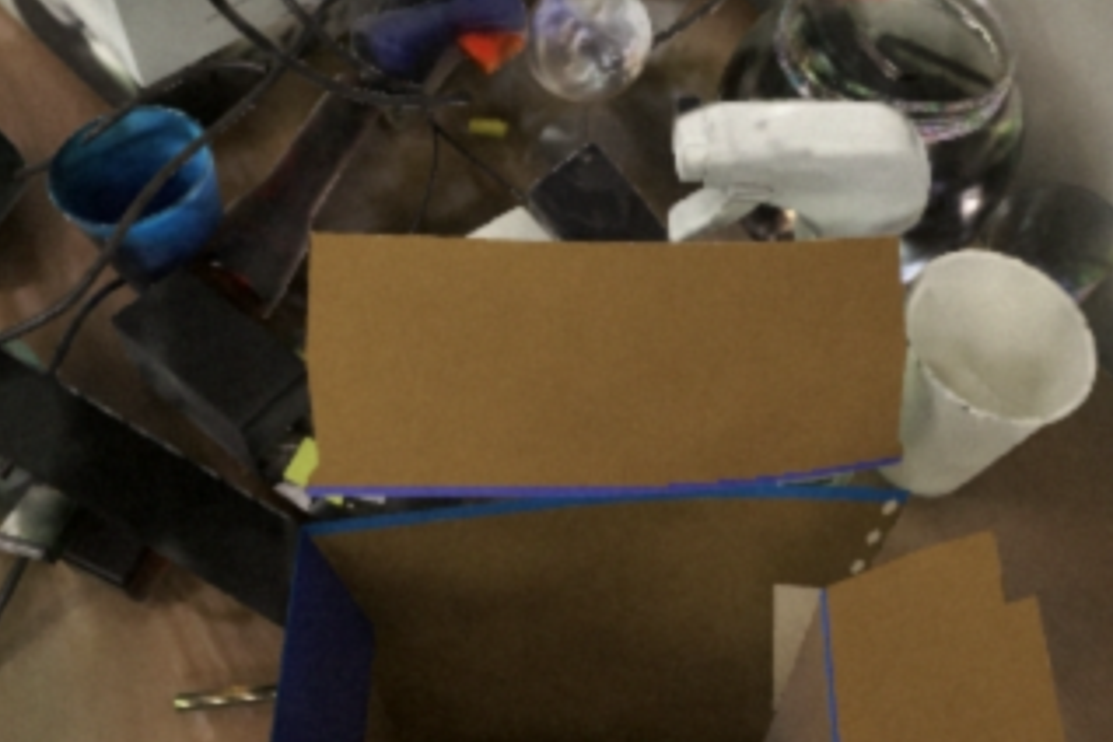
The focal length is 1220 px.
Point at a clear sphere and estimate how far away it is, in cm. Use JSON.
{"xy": [603, 61], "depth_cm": 63.5}
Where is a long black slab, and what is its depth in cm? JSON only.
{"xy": [176, 484], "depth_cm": 54.5}
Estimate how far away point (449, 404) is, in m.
0.357
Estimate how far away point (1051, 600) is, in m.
0.590
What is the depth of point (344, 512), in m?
0.571
